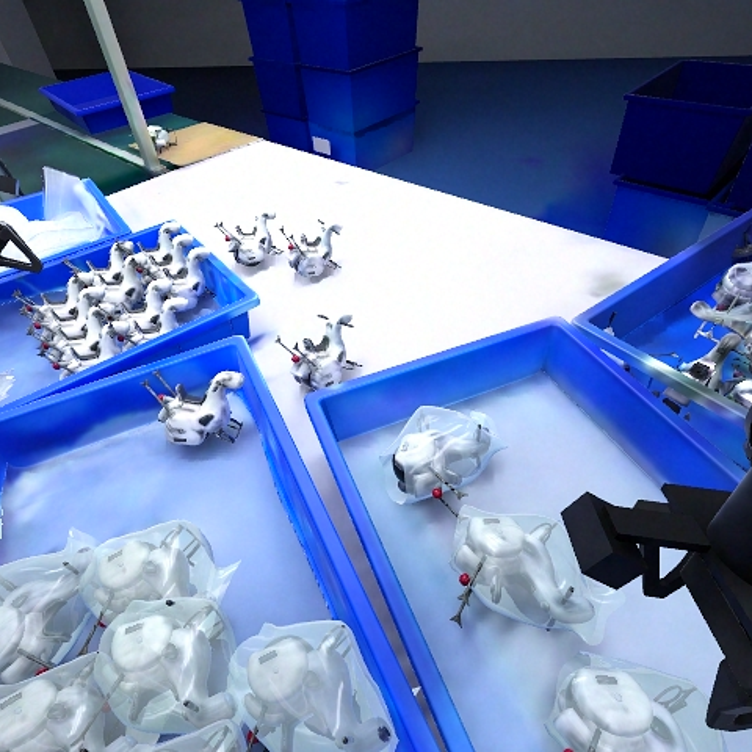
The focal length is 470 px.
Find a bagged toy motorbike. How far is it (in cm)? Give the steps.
Pixel: (279, 702)
Edge pixels: (233, 686), (378, 686)
Apparent size = 378 − 233 = 145 px
True size ≈ 12.3 cm
Distance from the camera = focal length × true size / apparent size = 470 × 12.3 / 145 = 39.9 cm
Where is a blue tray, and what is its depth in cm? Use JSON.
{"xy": [353, 401], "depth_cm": 60.7}
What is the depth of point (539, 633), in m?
0.455
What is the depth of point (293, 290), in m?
0.914
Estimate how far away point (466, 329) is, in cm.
79.1
